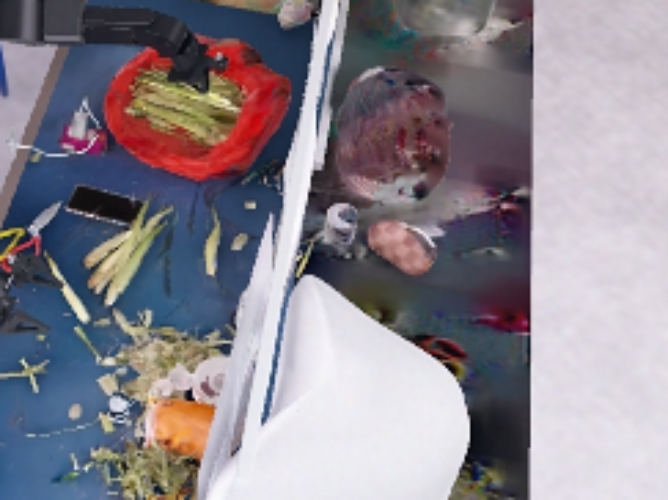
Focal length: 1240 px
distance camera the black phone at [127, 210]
2.65 metres
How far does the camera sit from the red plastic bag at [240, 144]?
2.68 metres
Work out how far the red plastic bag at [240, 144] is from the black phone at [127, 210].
0.28 metres
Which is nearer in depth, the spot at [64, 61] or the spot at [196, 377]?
The spot at [196, 377]
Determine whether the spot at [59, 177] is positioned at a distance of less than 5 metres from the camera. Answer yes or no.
Yes
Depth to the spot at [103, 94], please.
2.87 metres
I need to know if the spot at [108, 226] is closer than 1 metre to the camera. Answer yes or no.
No
